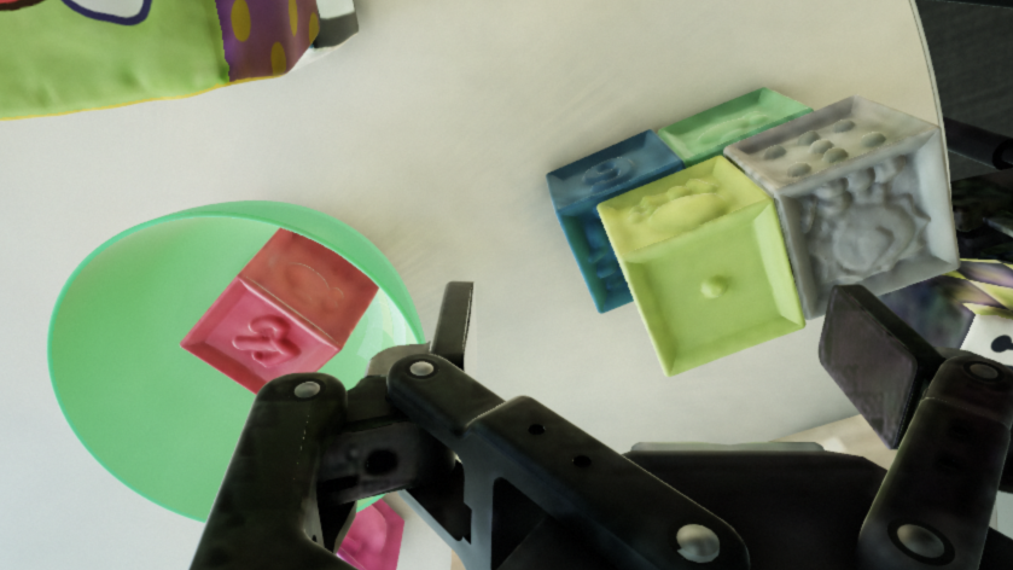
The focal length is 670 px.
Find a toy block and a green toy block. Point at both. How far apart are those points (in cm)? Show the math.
Toy block: pixel (734, 285), depth ~ 23.5 cm
Green toy block: pixel (760, 106), depth ~ 30.0 cm
Difference across the image ~ 8.5 cm
Depth difference = 30.0 - 23.5 = 6.5 cm
Total distance = sqrt(difference across the image**2 + depth difference**2) = sqrt(8.5**2 + 6.5**2) = 10.7 cm
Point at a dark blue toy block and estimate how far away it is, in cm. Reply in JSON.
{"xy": [639, 151], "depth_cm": 30.7}
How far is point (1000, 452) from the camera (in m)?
0.093
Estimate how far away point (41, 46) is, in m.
0.141
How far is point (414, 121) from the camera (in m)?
0.311
